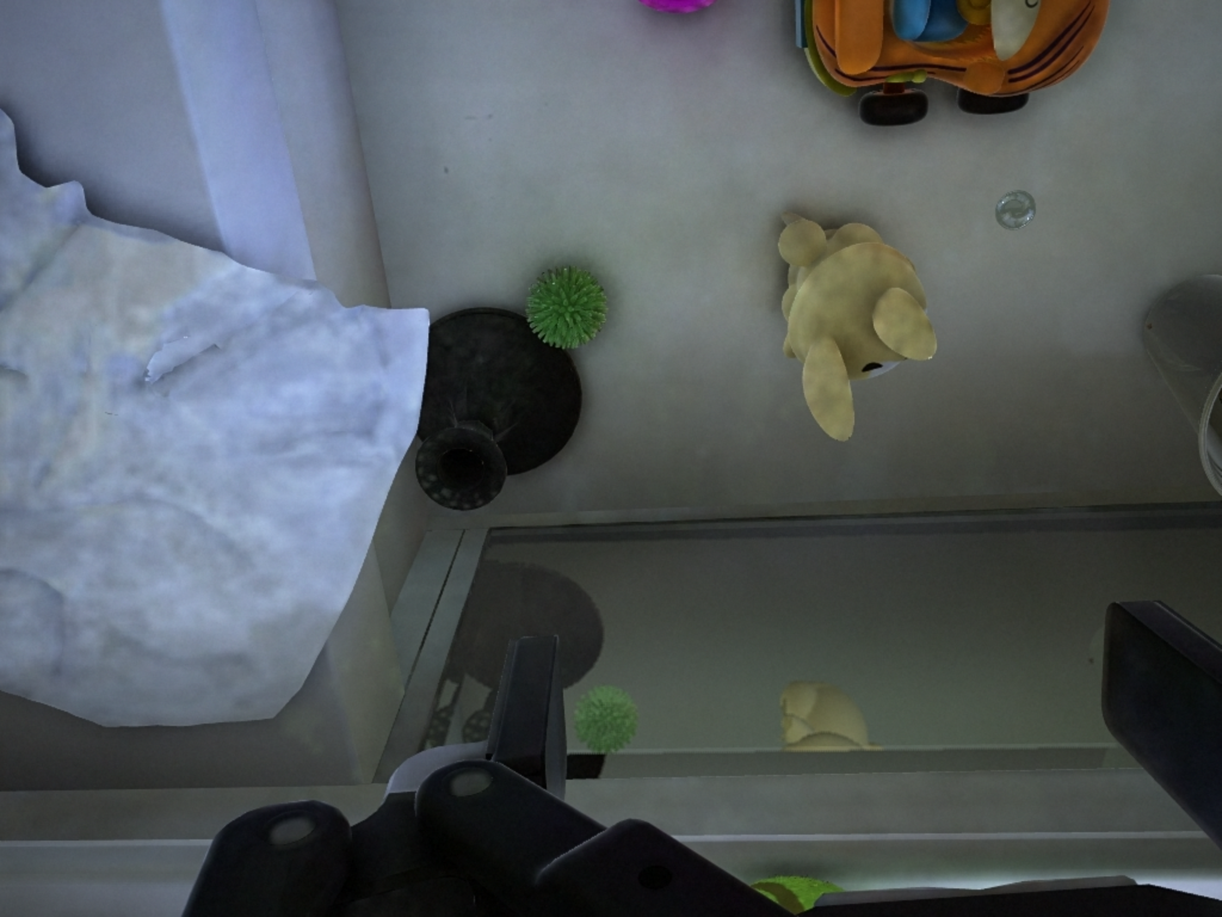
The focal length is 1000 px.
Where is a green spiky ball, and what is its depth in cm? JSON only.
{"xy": [565, 319], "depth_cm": 47.6}
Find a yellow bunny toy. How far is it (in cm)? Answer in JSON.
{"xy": [872, 297], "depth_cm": 39.9}
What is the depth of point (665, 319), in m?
0.507
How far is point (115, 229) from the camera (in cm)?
26.4
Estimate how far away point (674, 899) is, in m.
0.084
